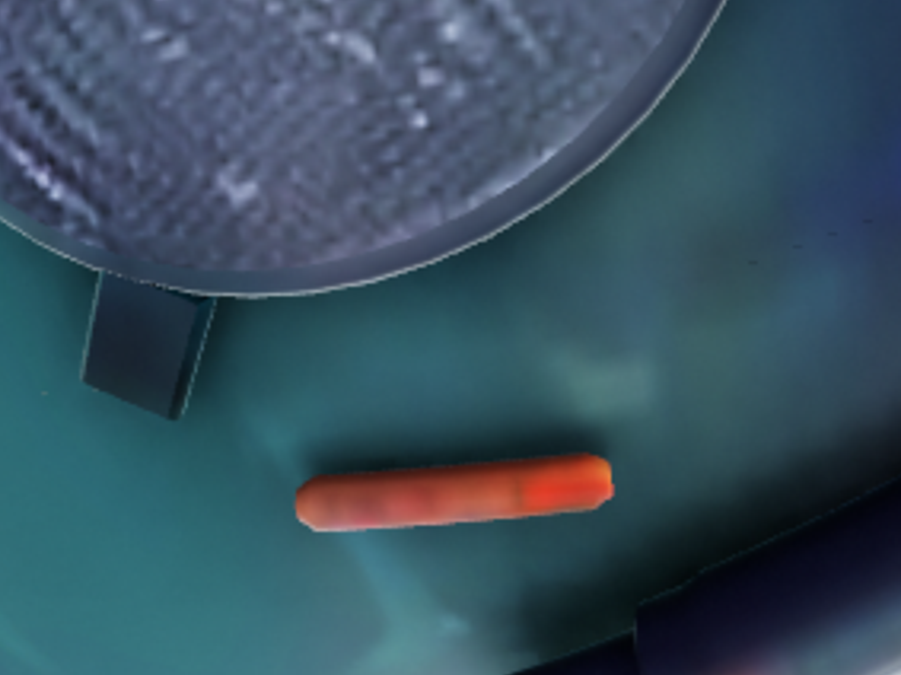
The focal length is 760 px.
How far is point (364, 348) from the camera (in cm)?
10.6
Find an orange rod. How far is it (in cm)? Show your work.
Pixel: (367, 495)
Edges: (296, 507), (611, 479)
Span in the image = sqrt((611 - 296)^2 + (507 - 479)^2) = 316 px
True span: about 4.7 cm
Distance from the camera = focal length * true span / span in the image = 760 * 4.7 / 316 = 11.3 cm
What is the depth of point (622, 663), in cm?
11.6
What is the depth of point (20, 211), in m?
0.085
